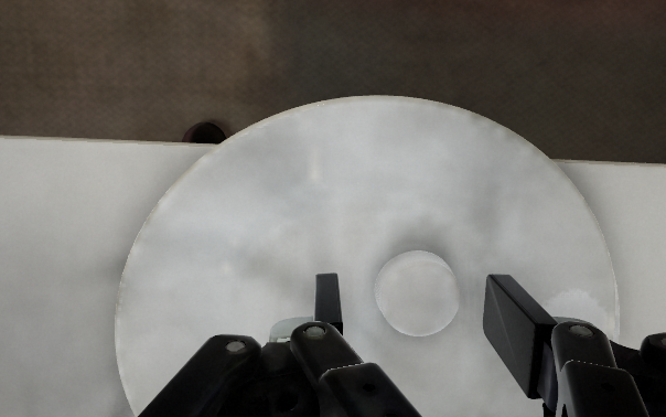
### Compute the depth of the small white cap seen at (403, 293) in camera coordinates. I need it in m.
The small white cap seen at (403, 293) appears at a camera distance of 0.169 m.

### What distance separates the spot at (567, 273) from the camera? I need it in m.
The camera depth at the spot at (567, 273) is 0.173 m.

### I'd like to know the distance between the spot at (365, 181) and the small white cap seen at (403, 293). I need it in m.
The actual distance between the spot at (365, 181) and the small white cap seen at (403, 293) is close to 0.040 m.

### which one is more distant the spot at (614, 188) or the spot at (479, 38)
Given the spot at (614, 188) and the spot at (479, 38), the farther one from the lens is the spot at (479, 38).

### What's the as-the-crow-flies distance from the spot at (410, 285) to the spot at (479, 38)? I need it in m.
Taking depth into account, the spot at (410, 285) and the spot at (479, 38) are 0.815 m apart.

